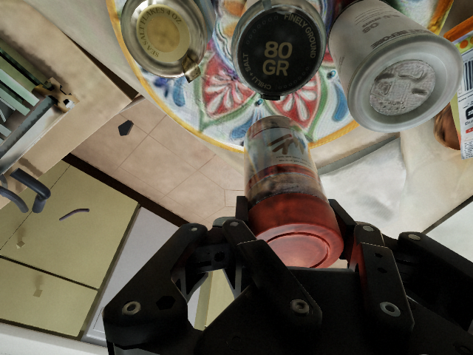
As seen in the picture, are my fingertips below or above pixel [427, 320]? above
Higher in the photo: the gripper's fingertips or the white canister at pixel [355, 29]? the white canister at pixel [355, 29]
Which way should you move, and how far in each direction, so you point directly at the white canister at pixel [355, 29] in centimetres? right by 4.1, then up by 11.3
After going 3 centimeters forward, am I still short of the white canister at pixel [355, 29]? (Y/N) N
